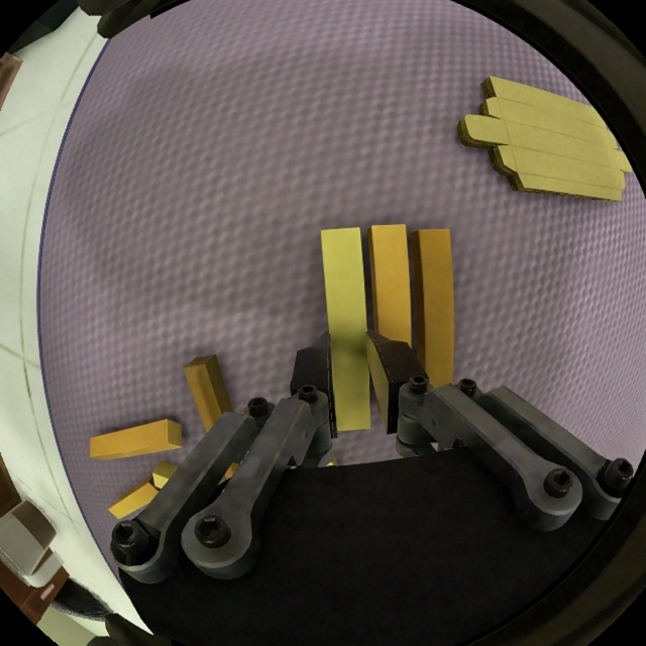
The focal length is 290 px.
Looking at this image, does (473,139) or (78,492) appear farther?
(78,492)

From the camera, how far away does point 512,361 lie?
16.1 cm

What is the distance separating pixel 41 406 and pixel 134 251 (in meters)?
0.220

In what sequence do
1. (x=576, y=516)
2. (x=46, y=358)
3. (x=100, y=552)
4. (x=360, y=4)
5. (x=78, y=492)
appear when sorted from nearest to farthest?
1. (x=576, y=516)
2. (x=360, y=4)
3. (x=46, y=358)
4. (x=78, y=492)
5. (x=100, y=552)

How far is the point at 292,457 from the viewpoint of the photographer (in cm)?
5.4

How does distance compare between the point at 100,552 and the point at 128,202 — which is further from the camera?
the point at 100,552

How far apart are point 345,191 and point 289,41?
0.384 feet

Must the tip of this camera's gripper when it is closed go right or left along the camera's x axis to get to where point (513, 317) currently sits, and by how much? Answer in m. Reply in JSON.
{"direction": "right", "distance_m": 0.109}

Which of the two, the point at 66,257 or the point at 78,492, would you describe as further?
the point at 78,492

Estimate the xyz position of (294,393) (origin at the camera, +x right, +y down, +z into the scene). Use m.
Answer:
(-0.008, 0.020, 0.081)

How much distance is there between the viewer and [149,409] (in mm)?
173

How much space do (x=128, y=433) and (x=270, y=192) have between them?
0.618 feet

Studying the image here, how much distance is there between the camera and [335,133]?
136 mm

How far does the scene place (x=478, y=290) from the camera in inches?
5.98

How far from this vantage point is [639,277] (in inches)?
5.65

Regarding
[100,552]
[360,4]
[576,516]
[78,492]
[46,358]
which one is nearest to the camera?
[576,516]

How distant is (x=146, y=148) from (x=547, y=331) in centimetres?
29.3

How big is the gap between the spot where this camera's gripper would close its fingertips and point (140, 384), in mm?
146

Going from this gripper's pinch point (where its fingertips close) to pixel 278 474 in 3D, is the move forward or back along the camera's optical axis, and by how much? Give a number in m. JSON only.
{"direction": "back", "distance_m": 0.094}

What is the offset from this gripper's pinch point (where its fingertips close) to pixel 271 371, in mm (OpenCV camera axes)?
(-42, 23, 24)

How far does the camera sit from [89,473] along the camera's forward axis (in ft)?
0.638

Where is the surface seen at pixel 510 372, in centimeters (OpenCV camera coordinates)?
(12.5, 3.3, 16.2)

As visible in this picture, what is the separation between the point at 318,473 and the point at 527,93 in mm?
232

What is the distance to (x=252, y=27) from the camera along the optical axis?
117 millimetres

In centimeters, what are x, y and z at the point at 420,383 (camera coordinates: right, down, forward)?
(2.6, 1.6, 7.3)

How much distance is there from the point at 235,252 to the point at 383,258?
0.079 meters

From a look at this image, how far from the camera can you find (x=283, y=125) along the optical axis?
13.5 cm
